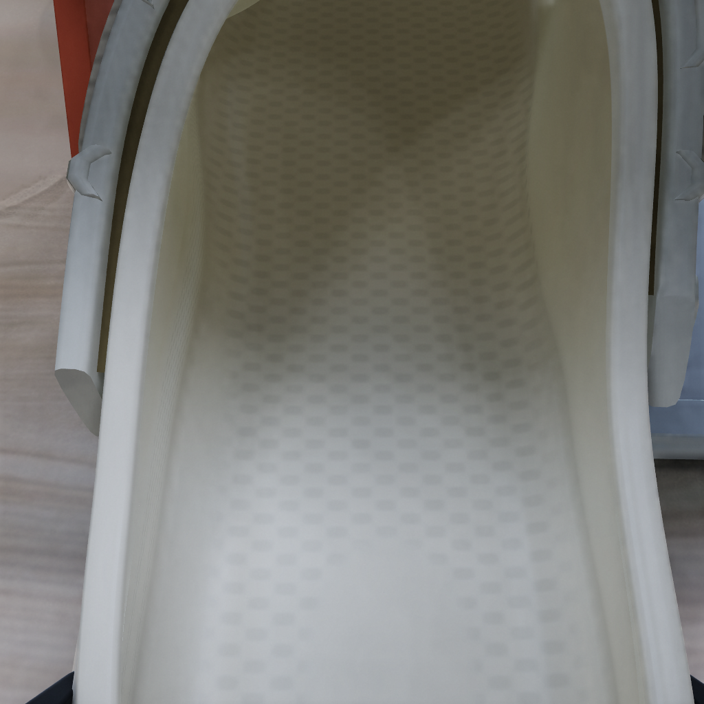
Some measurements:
- Estimate the camera's range to pixel <172, 106>. No need to be exact. Tell me briefly.
- About 4 inches from the camera.
- How far is pixel <172, 106> away from pixel <498, 106>? No need to be exact. Tell me briefly.
- About 4 inches.
- how far away is pixel <347, 613> from the camera in this shot
No need to be exact. Tell me briefly.
- Somewhere near 5 inches.
- quick check: pixel <94, 528> or pixel <498, 106> closer to cam? Answer in a sentence.
- The nearer one is pixel <94, 528>.
- What's the 3D distance pixel <199, 576> to pixel <347, 613>? No need to be exact. Tell me briefly.
- 1 inch
- Work out how far pixel <199, 576> is from the camera's viewpoint. No need to be exact. Tell me briefly.
- 5 inches or so.
- How far does the camera sit from pixel <631, 290>? No need to be exact. Answer in a sentence.
- It's roughly 4 inches from the lens.
